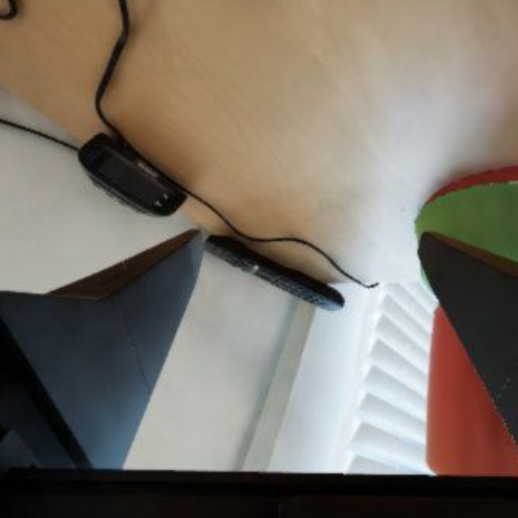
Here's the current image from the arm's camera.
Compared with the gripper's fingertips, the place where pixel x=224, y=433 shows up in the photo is lower.
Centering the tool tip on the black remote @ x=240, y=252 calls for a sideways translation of 7cm left.
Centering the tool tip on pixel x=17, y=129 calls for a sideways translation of 29cm left.
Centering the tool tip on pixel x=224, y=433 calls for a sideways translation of 9cm left.
